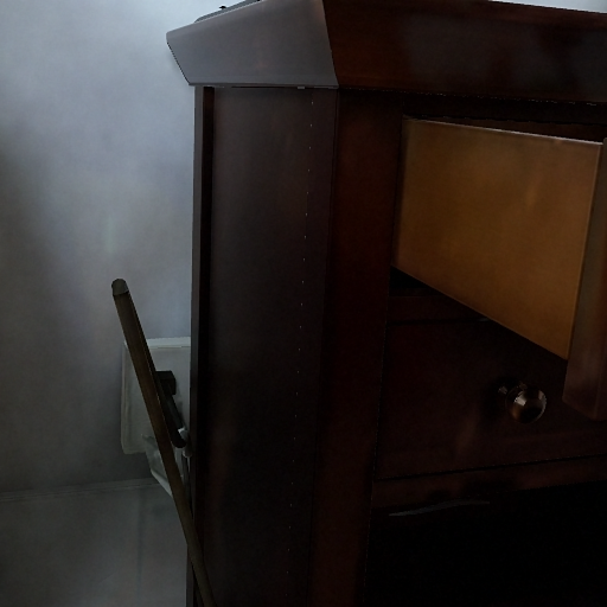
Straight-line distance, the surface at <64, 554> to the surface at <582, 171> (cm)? 77.9cm
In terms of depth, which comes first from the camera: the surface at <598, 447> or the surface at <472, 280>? the surface at <472, 280>
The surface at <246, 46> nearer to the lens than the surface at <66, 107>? yes
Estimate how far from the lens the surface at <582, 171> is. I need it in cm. 29.7cm
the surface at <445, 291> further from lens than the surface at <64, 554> no
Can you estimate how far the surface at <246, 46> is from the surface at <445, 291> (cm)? 23.6cm
